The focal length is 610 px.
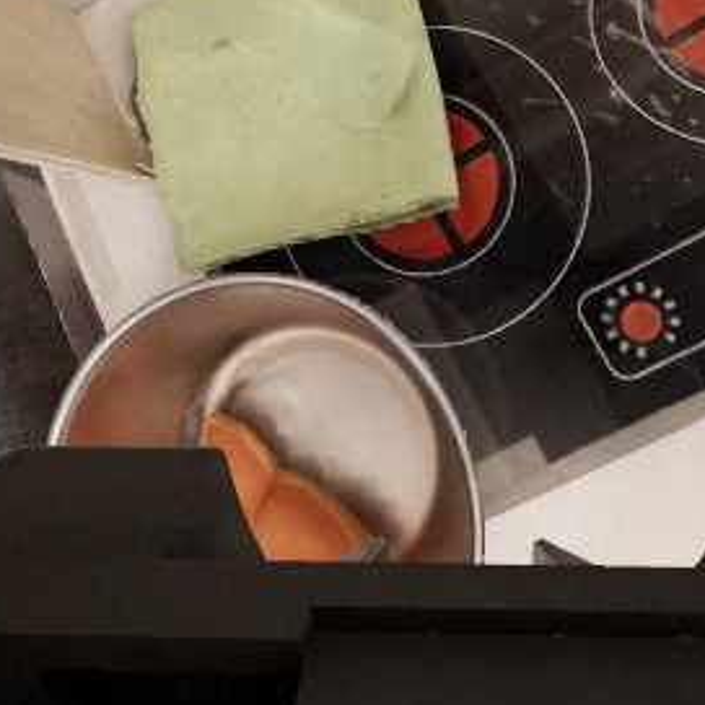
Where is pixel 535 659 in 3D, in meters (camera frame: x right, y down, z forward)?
(0.011, 0.016, 0.038)

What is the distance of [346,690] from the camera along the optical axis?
0.038m

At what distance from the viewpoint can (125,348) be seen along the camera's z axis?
18.3 cm

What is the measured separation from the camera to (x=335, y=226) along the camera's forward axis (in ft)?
0.645

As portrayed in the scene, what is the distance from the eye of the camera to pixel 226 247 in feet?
0.689

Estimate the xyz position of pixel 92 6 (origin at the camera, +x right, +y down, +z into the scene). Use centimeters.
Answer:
(-10.1, -13.9, 22.8)

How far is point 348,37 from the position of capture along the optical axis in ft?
0.612

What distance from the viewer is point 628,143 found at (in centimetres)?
17.1

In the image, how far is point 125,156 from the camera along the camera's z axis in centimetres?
21.3

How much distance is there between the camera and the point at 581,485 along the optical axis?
7.67 inches
